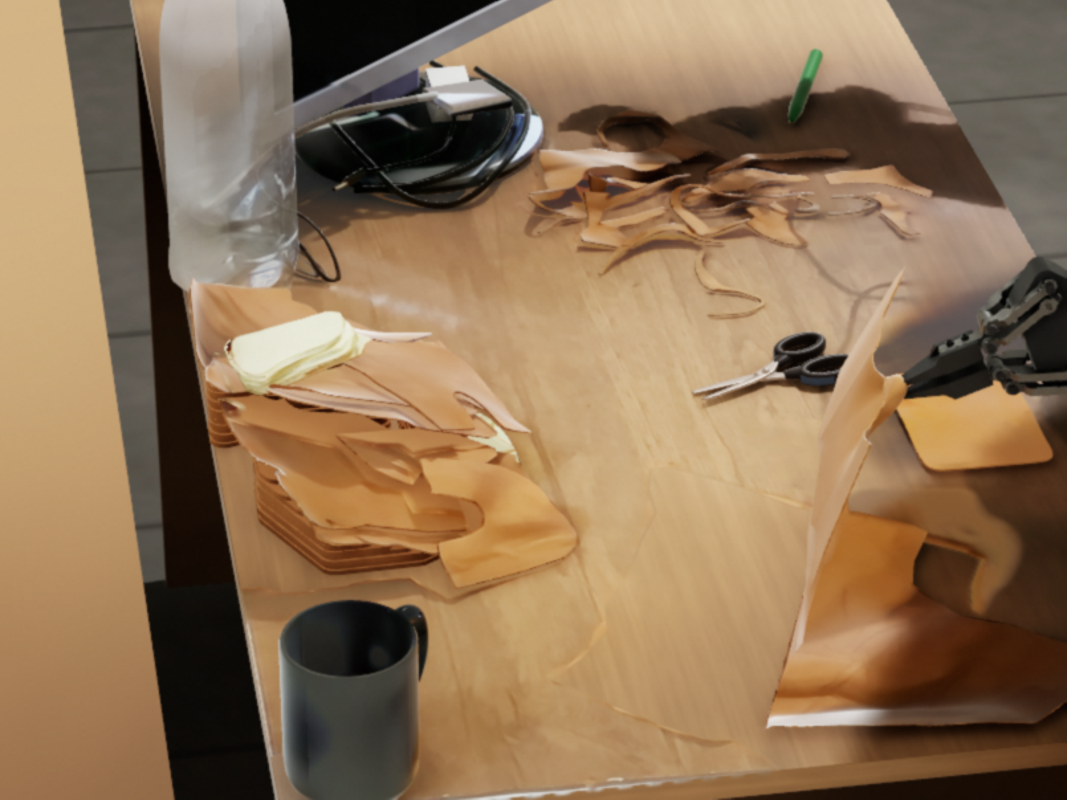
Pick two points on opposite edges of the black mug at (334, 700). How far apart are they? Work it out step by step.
Actual span ≈ 8.4 cm
Edge pixels: (281, 700), (418, 700)
Span in pixels = 418 − 281 = 137 px
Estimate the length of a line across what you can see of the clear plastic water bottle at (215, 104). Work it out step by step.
Actual span ≈ 9.6 cm
Edge pixels: (163, 107), (292, 102)
Span in pixels = √((292 − 163)² + (107 − 102)²) = 129 px
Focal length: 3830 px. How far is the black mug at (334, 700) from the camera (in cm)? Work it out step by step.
Depth = focal length × actual span / span in pixels = 3830 × 8.4 / 137 = 234.8 cm
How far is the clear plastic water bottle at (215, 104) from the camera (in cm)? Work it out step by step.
Depth = focal length × actual span / span in pixels = 3830 × 9.6 / 129 = 285.0 cm
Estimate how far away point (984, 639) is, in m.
2.501
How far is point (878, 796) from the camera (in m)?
2.454
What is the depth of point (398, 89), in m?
3.146
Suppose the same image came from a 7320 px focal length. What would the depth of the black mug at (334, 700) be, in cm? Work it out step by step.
Depth = focal length × actual span / span in pixels = 7320 × 8.4 / 137 = 448.8 cm
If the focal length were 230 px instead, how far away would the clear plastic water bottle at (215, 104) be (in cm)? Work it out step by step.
Depth = focal length × actual span / span in pixels = 230 × 9.6 / 129 = 17.1 cm
